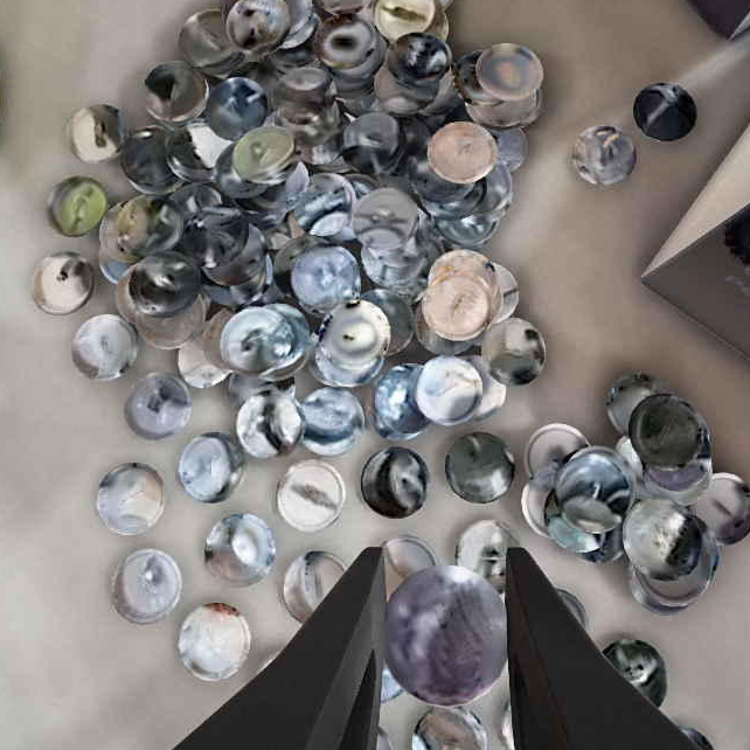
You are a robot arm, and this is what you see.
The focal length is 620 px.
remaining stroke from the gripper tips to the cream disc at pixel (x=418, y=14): 138 mm
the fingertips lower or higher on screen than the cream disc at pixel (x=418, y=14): Lower
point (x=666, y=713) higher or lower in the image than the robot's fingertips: Lower
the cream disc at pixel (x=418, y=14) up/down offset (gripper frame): Up by 96 mm
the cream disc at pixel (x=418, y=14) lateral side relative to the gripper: Left
